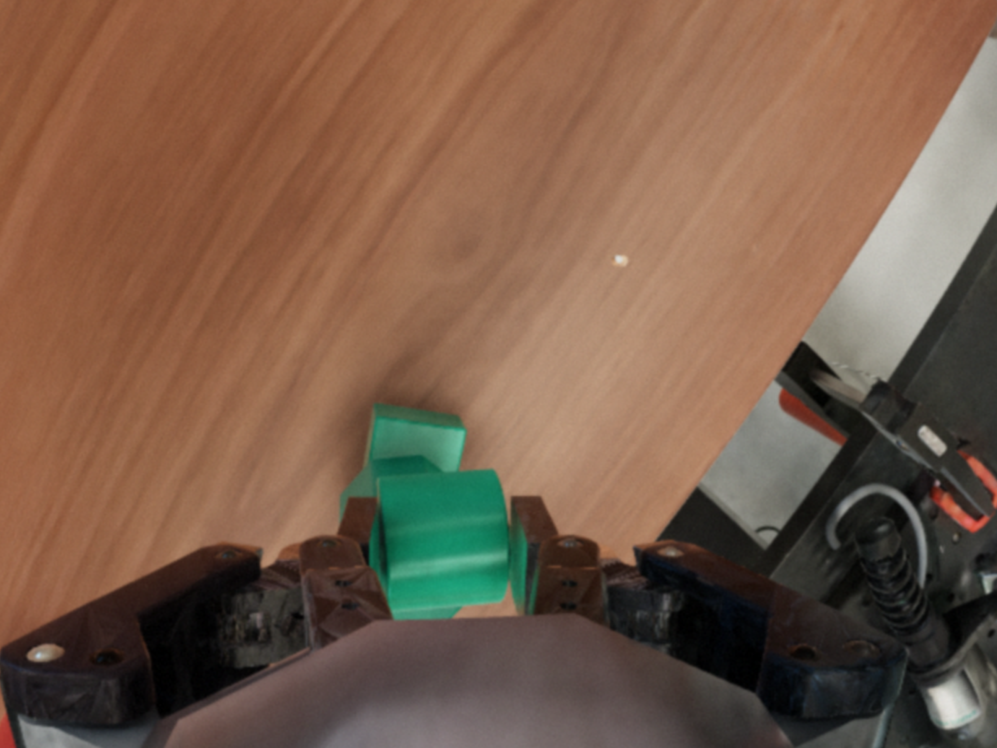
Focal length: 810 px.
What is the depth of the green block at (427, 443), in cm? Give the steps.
Actual span ≈ 2.9 cm
Edges: (367, 434), (463, 449)
Span in the image = √((463 - 367)² + (449 - 434)²) = 97 px
Distance = focal length × actual span / span in the image = 810 × 2.9 / 97 = 24.2 cm
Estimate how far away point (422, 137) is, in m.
0.23
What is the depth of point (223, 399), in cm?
25.2
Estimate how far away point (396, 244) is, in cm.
24.0
